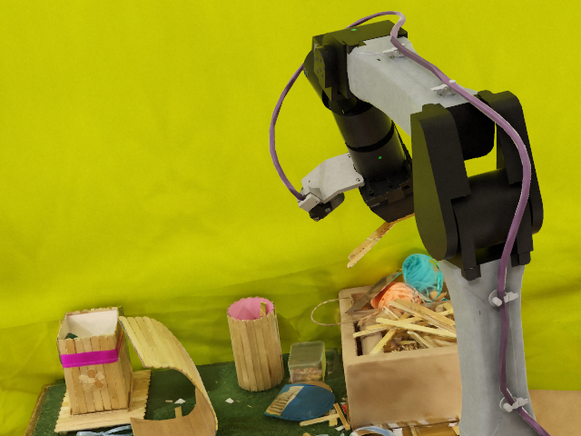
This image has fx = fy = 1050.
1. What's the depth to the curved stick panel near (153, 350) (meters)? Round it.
The depth is 1.2 m.
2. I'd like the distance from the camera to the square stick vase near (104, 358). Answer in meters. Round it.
1.3 m.
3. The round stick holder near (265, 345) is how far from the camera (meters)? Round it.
Roughly 1.4 m.
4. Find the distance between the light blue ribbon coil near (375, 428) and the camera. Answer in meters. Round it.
It's roughly 1.3 m from the lens.
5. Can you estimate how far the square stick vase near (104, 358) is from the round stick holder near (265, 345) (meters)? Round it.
That's roughly 0.2 m.
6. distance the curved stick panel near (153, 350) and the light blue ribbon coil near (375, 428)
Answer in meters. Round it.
That's roughly 0.3 m.
